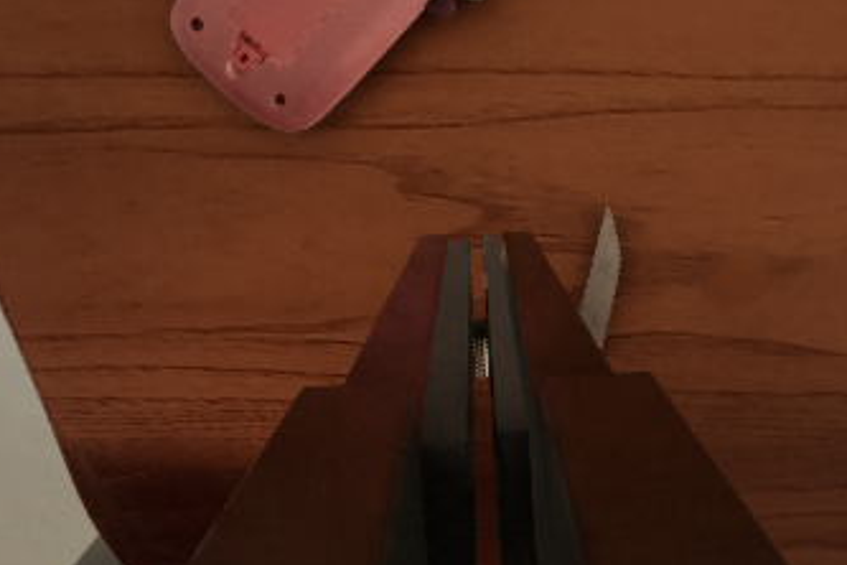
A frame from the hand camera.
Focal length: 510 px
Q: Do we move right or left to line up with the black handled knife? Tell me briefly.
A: Confirmed: right.
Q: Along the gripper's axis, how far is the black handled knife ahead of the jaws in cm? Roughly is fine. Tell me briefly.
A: 15 centimeters more.
